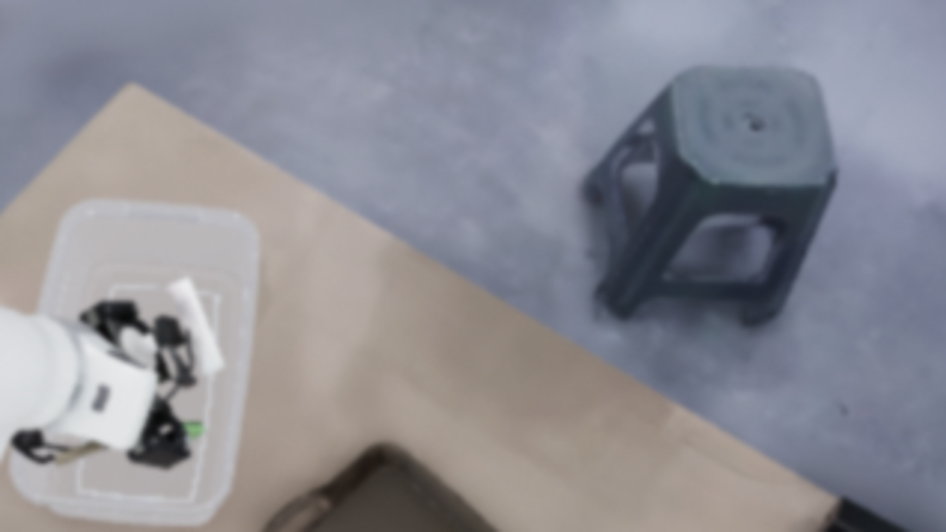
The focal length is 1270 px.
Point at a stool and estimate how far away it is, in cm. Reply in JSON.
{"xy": [745, 170], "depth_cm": 203.7}
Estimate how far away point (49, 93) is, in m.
2.632
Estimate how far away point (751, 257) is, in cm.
245.4
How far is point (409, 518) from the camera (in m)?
1.260
